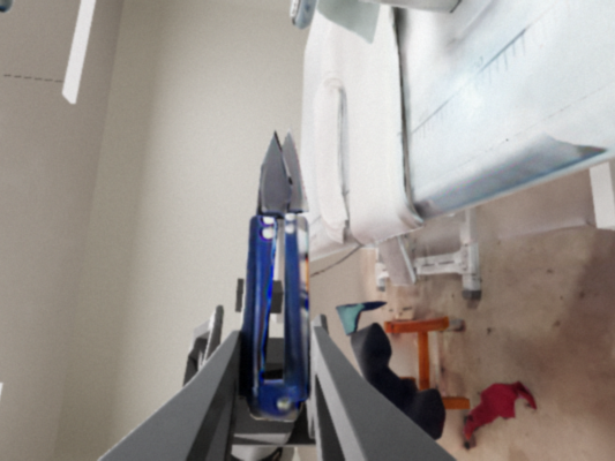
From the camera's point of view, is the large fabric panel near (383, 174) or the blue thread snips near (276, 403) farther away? the large fabric panel
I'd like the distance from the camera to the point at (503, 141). 15.8 centimetres
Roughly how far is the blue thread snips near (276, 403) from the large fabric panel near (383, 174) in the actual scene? 20.0 centimetres
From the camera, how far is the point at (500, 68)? 16.3 centimetres
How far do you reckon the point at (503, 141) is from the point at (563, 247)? 100.8 centimetres
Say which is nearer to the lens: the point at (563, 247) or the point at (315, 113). the point at (315, 113)
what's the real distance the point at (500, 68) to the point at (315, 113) 44.1 centimetres
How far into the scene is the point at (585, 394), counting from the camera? 86.8 centimetres
